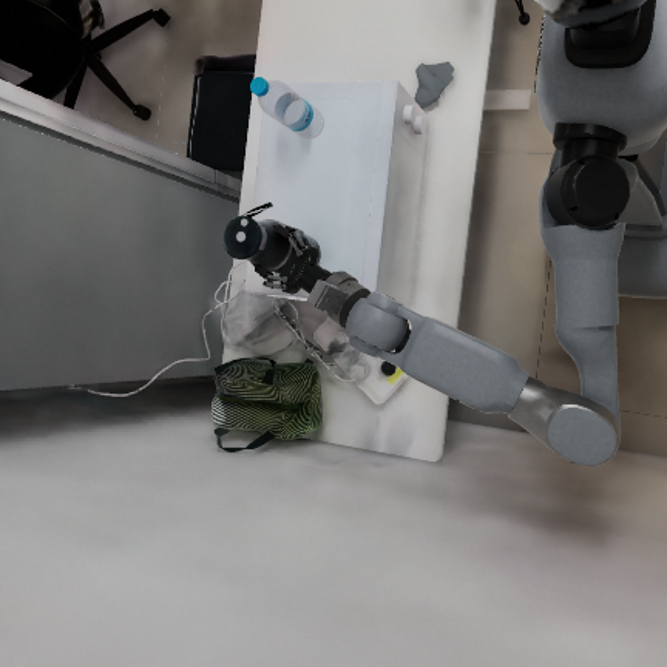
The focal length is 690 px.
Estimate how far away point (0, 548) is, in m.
0.840
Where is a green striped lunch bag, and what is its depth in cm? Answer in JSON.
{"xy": [284, 406], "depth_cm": 156.4}
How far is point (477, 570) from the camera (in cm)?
95.9
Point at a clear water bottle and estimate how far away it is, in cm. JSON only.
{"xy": [283, 111], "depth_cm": 128.2}
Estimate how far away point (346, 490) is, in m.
1.295
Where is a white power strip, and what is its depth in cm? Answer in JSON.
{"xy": [377, 386], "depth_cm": 161.9}
